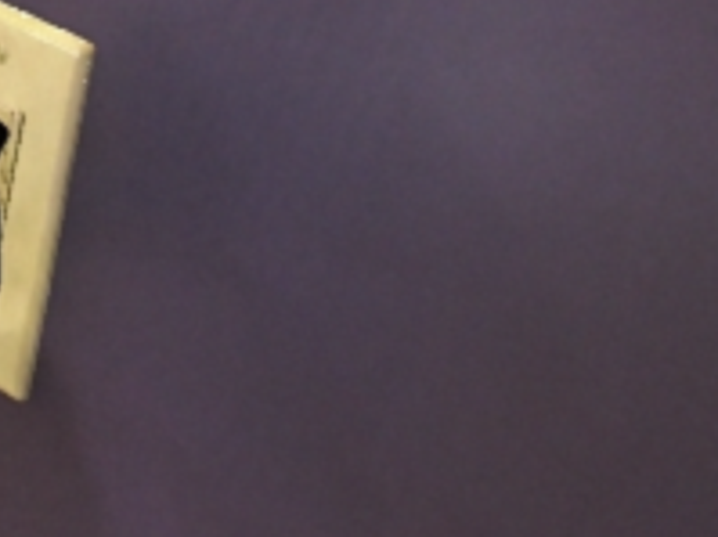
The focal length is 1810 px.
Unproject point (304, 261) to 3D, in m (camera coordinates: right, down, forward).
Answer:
(-0.015, -0.002, 0.512)

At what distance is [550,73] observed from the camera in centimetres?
45.3

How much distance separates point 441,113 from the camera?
476 millimetres

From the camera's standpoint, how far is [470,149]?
471 millimetres

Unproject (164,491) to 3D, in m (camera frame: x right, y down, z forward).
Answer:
(-0.060, 0.070, 0.559)

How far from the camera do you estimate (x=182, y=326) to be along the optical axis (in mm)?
549

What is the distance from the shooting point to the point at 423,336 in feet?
1.591

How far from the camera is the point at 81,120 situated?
575 mm

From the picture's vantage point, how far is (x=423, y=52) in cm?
47.9

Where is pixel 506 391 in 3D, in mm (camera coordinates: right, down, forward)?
(37, 31, 467)

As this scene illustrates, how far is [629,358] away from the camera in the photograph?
442 mm

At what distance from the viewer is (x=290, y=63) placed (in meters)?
0.512
